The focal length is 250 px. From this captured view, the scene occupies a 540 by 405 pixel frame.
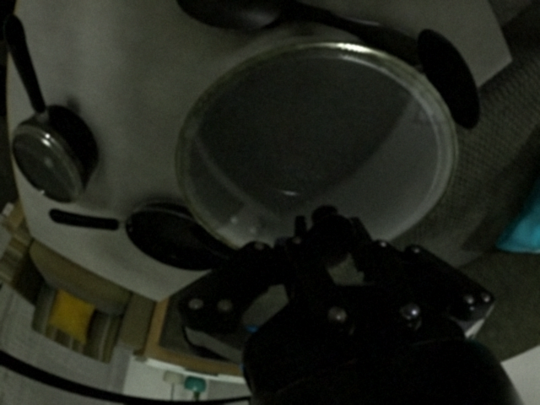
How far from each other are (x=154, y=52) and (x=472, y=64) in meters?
0.36

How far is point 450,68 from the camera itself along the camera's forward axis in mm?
118

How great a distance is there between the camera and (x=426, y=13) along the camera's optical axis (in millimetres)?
160

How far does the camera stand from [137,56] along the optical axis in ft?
0.70

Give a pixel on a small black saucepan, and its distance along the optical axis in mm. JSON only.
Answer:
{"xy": [78, 132], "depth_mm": 252}

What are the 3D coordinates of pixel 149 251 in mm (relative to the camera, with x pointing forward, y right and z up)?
(480, -256, -103)

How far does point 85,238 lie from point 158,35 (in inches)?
22.33

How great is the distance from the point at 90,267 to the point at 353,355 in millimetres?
921

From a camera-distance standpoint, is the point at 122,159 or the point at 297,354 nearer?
the point at 297,354

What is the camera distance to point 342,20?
0.16 meters

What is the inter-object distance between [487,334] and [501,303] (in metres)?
0.10

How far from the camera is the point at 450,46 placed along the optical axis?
0.350 ft

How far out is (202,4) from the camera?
0.528ft

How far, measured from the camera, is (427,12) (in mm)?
159

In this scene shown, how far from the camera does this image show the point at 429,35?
10.8 cm

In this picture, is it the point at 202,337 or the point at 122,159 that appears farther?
the point at 122,159

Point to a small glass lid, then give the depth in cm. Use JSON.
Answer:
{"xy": [48, 169], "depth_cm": 25.7}

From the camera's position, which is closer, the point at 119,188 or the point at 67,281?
the point at 119,188

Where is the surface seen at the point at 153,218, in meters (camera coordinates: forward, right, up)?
(0.427, -0.217, -0.029)
